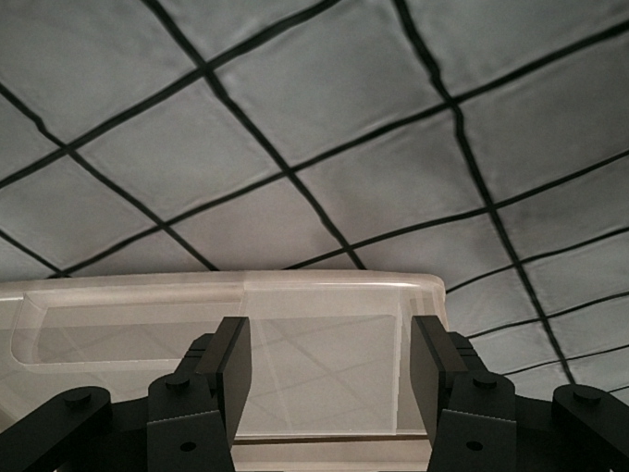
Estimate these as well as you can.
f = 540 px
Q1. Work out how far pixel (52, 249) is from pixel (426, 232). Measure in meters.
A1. 0.126 m

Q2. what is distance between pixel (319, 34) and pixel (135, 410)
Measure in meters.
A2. 0.093 m

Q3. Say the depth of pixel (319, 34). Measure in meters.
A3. 0.126 m

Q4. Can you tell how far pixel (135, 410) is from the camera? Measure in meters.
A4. 0.112 m

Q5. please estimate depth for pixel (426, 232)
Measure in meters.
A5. 0.173 m

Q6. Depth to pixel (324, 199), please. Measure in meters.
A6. 0.167 m

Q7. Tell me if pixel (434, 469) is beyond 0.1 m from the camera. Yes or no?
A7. No

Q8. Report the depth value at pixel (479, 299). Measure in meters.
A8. 0.204 m

